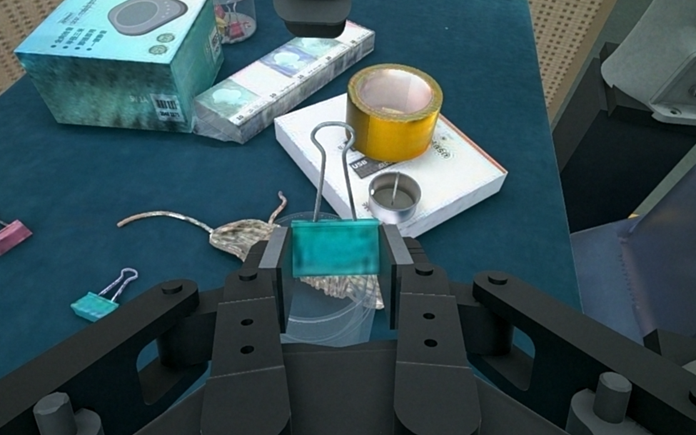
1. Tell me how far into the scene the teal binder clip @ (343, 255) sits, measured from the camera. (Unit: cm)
15.2 cm
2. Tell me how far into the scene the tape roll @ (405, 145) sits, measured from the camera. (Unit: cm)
44.0 cm
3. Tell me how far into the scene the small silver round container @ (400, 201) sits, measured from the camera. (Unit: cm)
41.5 cm
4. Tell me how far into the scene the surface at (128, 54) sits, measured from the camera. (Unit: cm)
44.9 cm
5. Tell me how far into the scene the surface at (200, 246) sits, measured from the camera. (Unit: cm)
41.7 cm
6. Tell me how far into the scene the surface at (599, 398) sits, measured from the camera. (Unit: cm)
7.5 cm
